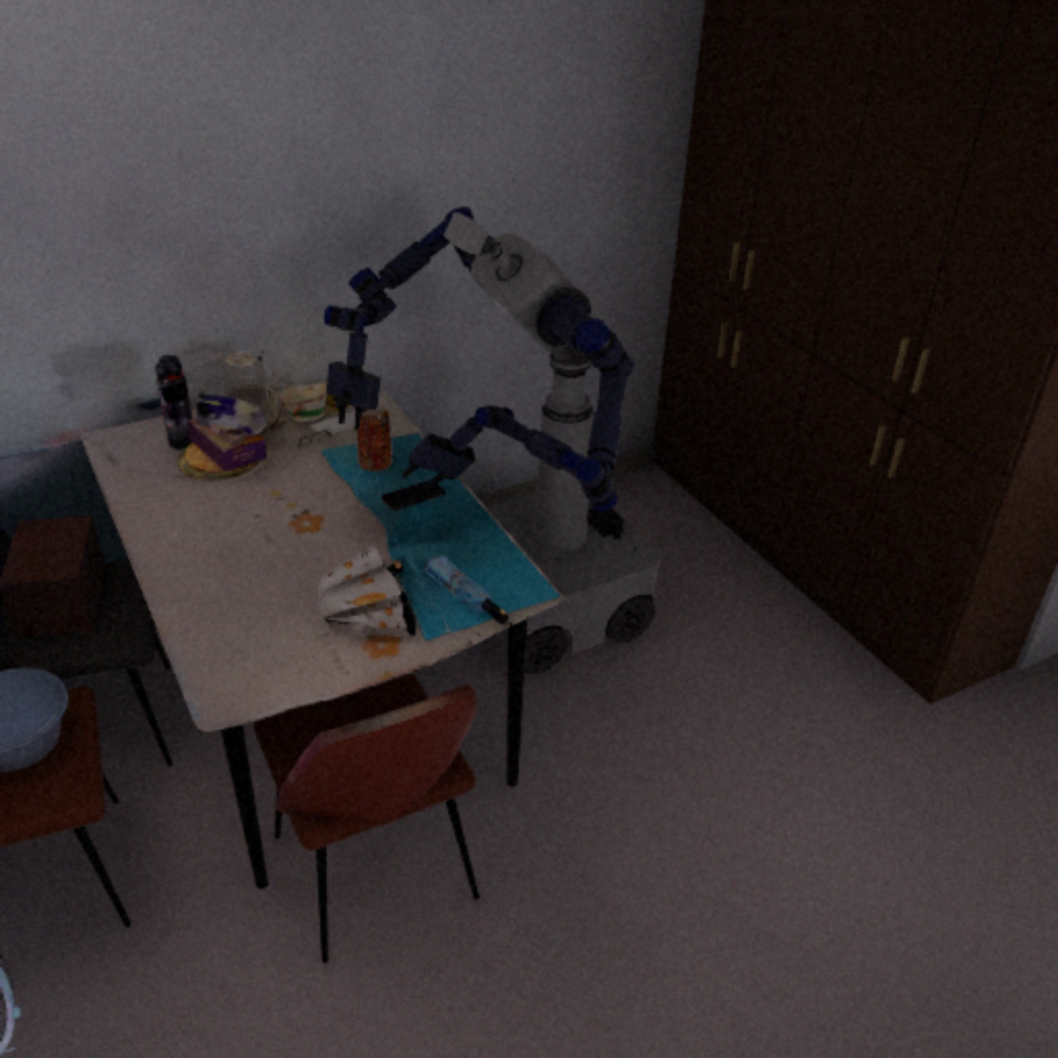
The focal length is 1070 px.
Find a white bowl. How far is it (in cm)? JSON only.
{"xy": [302, 397], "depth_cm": 342.0}
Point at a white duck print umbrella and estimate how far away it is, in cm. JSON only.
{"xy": [360, 608], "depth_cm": 256.9}
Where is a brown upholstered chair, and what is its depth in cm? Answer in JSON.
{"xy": [354, 792], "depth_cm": 237.4}
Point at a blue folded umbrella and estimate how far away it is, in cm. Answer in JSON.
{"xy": [443, 575], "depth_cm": 268.8}
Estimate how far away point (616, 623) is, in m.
3.570
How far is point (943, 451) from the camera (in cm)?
312.3
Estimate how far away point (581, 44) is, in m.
3.397
